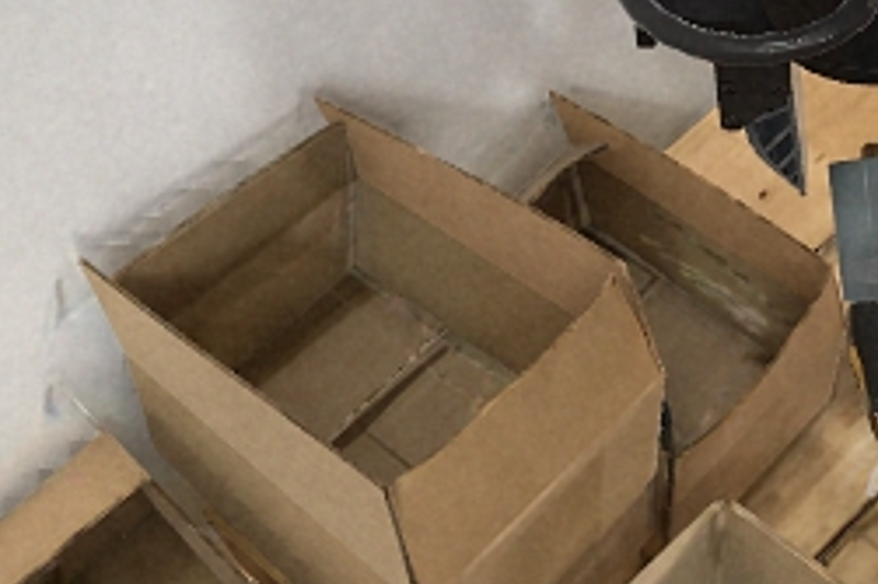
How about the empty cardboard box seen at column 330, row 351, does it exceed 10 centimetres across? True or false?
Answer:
True.
